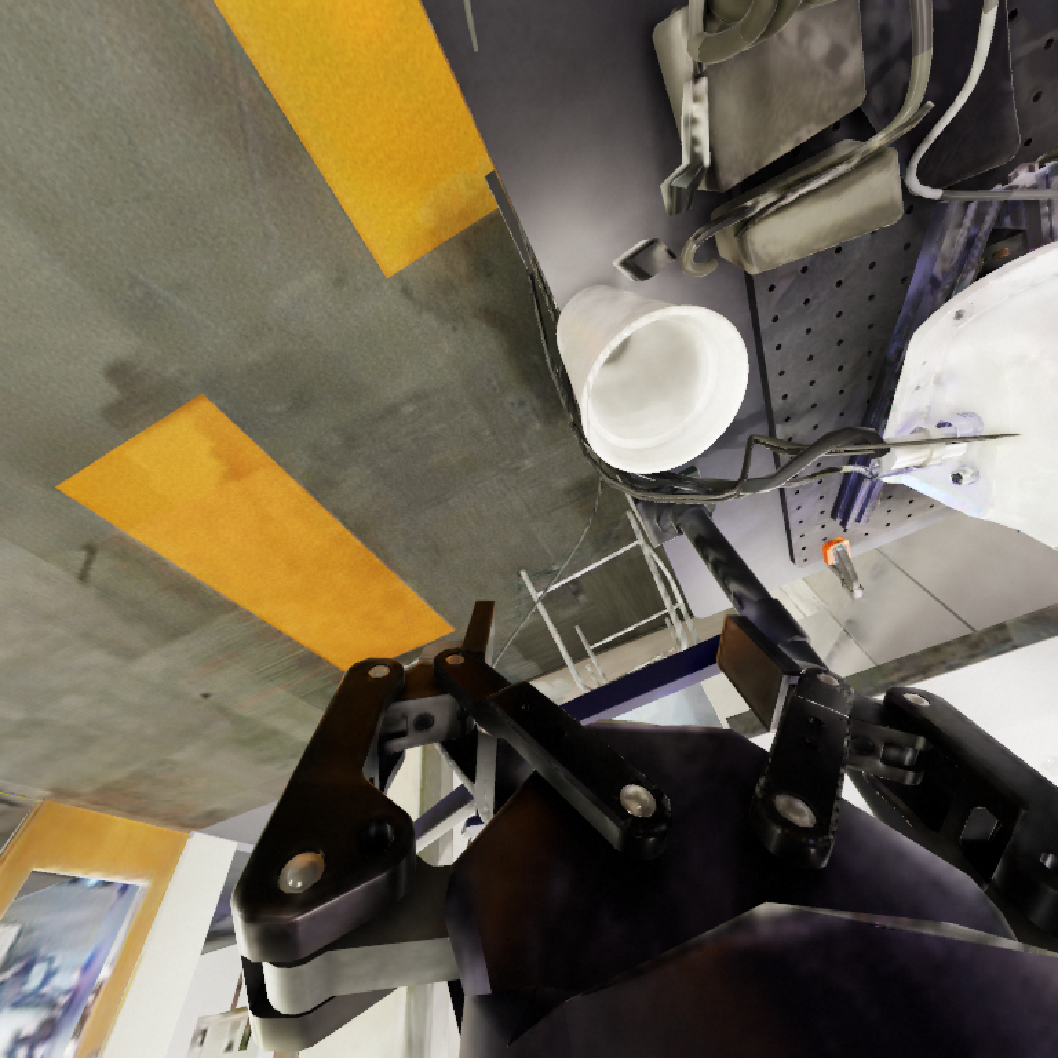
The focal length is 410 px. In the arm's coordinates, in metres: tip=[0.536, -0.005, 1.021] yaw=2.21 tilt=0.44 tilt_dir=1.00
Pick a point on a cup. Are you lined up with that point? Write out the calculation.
Cup: pixel (637, 422)
Spot straight below the gripper: (481, 270)
Error right in the picture ≈ 0.062 m
Error up in the picture ≈ 0.020 m, ignoring height (the point only appears below the landing spot because of the viewpoint)
Picture right, in the arm's axes = (cos(yaw), sin(yaw)) = (cos(2.21), sin(2.21)) = (-0.597, 0.803)
Picture up, in the arm's axes = (-sin(yaw), cos(yaw)) = (-0.803, -0.597)
Move = error right * picture right + error up * picture up = 0.062 * (-0.597, 0.803) + 0.020 * (-0.803, -0.597) = (-0.053, 0.038) m
New position = tip + move = (0.536, -0.005) + (-0.053, 0.038) = (0.483, 0.033) m
Distance to move = sqrt((-0.053)^2 + 0.038^2) = 0.065 m
Lined up (within 0.02 m)? 0.065 >= 0.02, so no
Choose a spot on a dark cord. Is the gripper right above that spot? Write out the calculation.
Dark cord: pixel (699, 237)
Spot straight below the gripper: (481, 270)
Error right in the picture ≈ 0.096 m
Error up in the picture ≈ 0.121 m
Picture right, in the arm's axes = (cos(yaw), sin(yaw)) = (cos(2.21), sin(2.21)) = (-0.597, 0.803)
Picture up, in the arm's axes = (-sin(yaw), cos(yaw)) = (-0.803, -0.597)
Move = error right * picture right + error up * picture up = 0.096 * (-0.597, 0.803) + 0.121 * (-0.803, -0.597) = (-0.154, 0.005) m
New position = tip + move = (0.536, -0.005) + (-0.154, 0.005) = (0.382, 0.000) m
Distance to move = sqrt((-0.154)^2 + 0.005^2) = 0.154 m
Lined up (within 0.02 m)? 0.154 >= 0.02, so no
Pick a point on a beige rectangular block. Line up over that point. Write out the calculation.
Beige rectangular block: pixel (827, 223)
Spot straight below the gripper: (481, 270)
Error right in the picture ≈ 0.180 m
Error up in the picture ≈ 0.132 m
Picture right, in the arm's axes = (cos(yaw), sin(yaw)) = (cos(2.21), sin(2.21)) = (-0.597, 0.803)
Picture up, in the arm's axes = (-sin(yaw), cos(yaw)) = (-0.803, -0.597)
Move = error right * picture right + error up * picture up = 0.180 * (-0.597, 0.803) + 0.132 * (-0.803, -0.597) = (-0.213, 0.066) m
New position = tip + move = (0.536, -0.005) + (-0.213, 0.066) = (0.323, 0.061) m
Distance to move = sqrt((-0.213)^2 + 0.066^2) = 0.223 m
Lined up before moving (within 0.02 m)? 0.223 >= 0.02, so no
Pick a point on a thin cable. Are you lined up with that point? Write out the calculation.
Thin cable: pixel (971, 83)
Spot straight below the gripper: (481, 270)
Error right in the picture ≈ 0.229 m
Error up in the picture ≈ 0.195 m
Picture right, in the arm's axes = (cos(yaw), sin(yaw)) = (cos(2.21), sin(2.21)) = (-0.597, 0.803)
Picture up, in the arm's axes = (-sin(yaw), cos(yaw)) = (-0.803, -0.597)
Move = error right * picture right + error up * picture up = 0.229 * (-0.597, 0.803) + 0.195 * (-0.803, -0.597) = (-0.293, 0.067) m
New position = tip + move = (0.536, -0.005) + (-0.293, 0.067) = (0.243, 0.062) m
Distance to move = sqrt((-0.293)^2 + 0.067^2) = 0.301 m
Lined up (within 0.02 m)? 0.301 >= 0.02, so no
